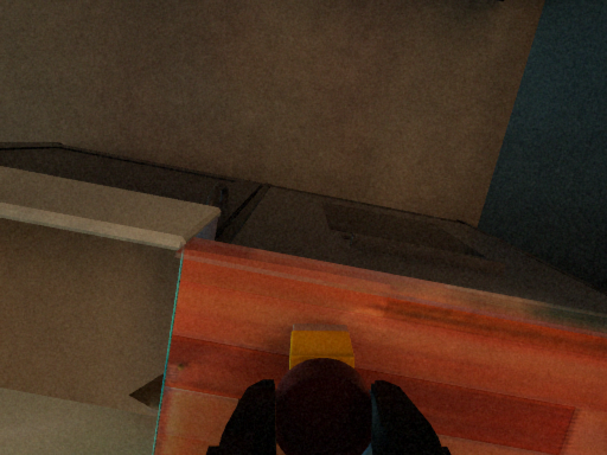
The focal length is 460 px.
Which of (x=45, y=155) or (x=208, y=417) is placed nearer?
(x=208, y=417)

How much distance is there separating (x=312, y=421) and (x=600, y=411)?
0.580ft

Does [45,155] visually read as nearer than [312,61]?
Yes

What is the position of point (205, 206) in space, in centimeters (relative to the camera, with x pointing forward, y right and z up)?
(32.7, -7.0, 1.5)

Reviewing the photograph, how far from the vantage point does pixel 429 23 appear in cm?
71.7

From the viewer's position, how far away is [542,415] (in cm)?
25.0

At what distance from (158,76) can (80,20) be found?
145mm

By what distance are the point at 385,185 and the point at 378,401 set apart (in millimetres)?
624

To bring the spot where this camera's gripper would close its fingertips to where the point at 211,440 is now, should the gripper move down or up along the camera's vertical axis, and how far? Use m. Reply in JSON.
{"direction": "down", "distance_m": 0.043}

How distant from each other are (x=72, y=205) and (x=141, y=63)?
0.553 meters

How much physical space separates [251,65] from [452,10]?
326mm

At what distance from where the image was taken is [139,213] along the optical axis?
0.869 ft

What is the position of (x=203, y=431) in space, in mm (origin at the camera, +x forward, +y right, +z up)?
(252, -55, -113)

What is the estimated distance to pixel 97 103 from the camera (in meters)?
0.741

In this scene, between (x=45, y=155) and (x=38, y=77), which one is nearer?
(x=45, y=155)

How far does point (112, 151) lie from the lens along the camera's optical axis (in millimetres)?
755

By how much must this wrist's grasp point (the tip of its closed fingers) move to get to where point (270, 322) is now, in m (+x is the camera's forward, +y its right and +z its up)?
(0.050, -0.025, 0.025)

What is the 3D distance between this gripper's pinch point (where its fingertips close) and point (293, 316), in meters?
0.059

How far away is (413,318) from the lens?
0.240 meters

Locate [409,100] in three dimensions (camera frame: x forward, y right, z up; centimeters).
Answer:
(73.9, 17.2, 20.7)

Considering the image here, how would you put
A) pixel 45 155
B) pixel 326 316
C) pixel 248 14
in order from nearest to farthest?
pixel 326 316
pixel 45 155
pixel 248 14

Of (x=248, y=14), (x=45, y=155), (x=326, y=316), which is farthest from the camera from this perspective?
(x=248, y=14)

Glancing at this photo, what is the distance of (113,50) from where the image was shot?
72.5 cm

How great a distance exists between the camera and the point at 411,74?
73.2cm

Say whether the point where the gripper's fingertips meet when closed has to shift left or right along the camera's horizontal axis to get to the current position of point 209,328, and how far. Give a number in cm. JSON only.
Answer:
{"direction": "left", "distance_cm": 5.8}

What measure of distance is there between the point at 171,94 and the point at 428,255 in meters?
0.529

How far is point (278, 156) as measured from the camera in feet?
2.483
